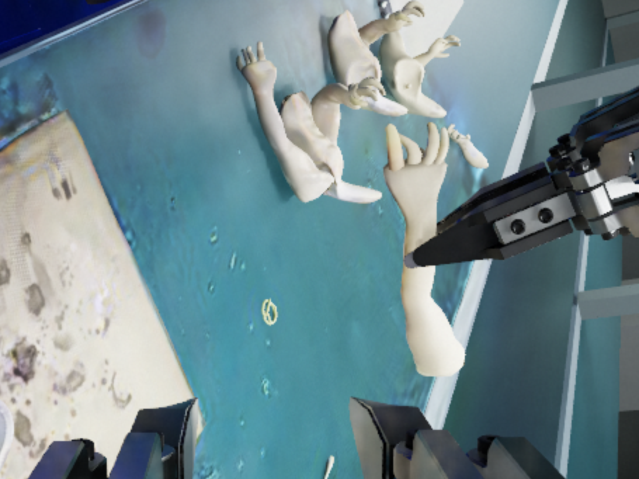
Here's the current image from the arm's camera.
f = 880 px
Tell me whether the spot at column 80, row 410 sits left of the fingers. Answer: yes
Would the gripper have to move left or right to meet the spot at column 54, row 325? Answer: left
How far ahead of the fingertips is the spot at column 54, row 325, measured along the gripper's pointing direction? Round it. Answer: ~10 centimeters
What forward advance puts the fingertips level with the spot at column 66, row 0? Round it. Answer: ~32 centimeters
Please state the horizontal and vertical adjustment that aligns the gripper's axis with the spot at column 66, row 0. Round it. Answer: 11 centimeters to the left, 15 centimeters up
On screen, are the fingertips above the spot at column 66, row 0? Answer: no
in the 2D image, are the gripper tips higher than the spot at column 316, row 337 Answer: no
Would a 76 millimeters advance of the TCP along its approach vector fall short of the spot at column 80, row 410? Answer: yes
